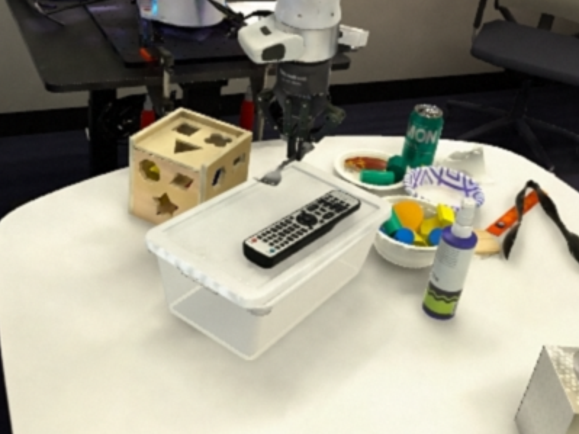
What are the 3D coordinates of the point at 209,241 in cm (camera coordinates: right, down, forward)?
(-10.5, 3.2, 102.0)

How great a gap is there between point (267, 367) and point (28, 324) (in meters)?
0.32

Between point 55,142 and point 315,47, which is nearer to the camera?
point 315,47

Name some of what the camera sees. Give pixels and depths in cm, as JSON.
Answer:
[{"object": "wooden shape sorter box", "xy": [166, 145], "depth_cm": 119.8}, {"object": "spray bottle", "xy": [457, 241], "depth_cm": 106.1}, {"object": "clear plastic storage box", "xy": [245, 333], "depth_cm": 98.1}, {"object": "crumpled paper tissue", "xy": [469, 164], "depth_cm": 154.6}]

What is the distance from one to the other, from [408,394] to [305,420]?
14.7cm

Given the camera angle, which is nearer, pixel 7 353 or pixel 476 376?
pixel 7 353

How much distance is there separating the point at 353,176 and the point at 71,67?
0.55 m

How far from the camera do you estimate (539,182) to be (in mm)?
1532

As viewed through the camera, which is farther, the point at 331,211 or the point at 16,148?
the point at 16,148

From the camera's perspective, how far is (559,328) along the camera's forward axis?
3.780 ft

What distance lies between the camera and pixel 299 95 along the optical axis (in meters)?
1.06

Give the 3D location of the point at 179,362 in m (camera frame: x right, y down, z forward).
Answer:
(-0.141, 0.185, 1.000)

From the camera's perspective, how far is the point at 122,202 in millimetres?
1286

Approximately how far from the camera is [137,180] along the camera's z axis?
1217 millimetres

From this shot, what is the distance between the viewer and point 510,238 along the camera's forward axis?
126.8cm

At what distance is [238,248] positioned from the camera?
101.3 centimetres

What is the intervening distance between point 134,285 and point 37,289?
0.432 ft

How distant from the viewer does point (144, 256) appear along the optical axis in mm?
1173
